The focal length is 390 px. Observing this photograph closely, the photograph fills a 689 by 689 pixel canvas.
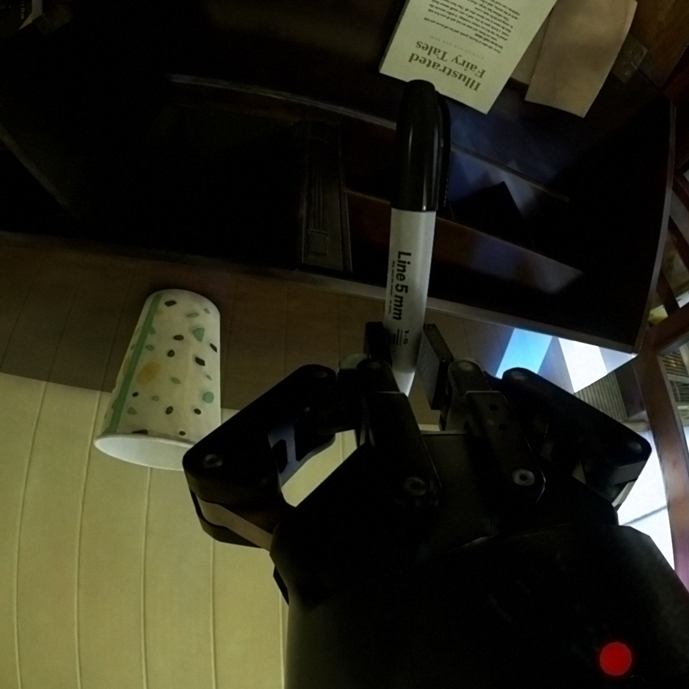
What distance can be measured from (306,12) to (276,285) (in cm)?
28.0

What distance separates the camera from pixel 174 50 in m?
0.298

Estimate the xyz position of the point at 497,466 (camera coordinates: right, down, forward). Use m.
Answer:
(0.035, 0.028, 0.082)

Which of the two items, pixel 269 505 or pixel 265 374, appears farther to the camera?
pixel 265 374

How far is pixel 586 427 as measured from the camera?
0.329ft

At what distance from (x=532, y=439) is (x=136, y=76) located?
411mm

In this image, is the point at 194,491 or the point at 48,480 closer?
the point at 194,491

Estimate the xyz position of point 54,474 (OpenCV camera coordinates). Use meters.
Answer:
(-0.353, 0.162, 0.369)

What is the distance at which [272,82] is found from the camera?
0.348m

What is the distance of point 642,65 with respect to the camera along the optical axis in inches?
11.39

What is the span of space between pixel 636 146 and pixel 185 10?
0.557m

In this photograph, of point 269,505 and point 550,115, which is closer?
point 269,505

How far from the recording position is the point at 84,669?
0.269 metres

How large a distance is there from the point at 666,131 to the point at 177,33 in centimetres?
57.5

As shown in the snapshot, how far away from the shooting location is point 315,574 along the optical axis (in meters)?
0.064

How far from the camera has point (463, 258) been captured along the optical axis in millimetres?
419

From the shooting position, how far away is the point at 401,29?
11.17 inches
